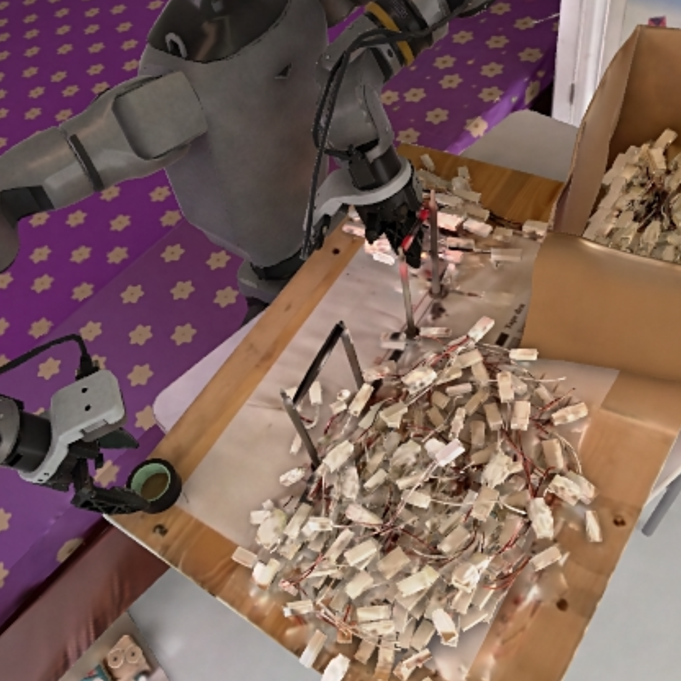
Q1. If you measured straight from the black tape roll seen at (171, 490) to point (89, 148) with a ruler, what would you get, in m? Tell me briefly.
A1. 0.326 m or so.

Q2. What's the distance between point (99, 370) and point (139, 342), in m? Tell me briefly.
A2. It comes to 0.725 m.

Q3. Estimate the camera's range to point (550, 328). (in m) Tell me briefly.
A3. Approximately 0.633 m.

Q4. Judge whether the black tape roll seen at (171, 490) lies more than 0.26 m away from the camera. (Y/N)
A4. Y.

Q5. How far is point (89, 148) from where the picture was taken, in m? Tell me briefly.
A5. 0.588 m or so.

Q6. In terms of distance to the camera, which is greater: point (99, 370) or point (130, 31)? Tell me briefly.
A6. point (130, 31)

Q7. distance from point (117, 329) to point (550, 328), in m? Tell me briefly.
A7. Around 0.908 m, point to point.

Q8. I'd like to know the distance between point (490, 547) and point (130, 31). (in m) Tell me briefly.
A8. Just about 1.905 m.

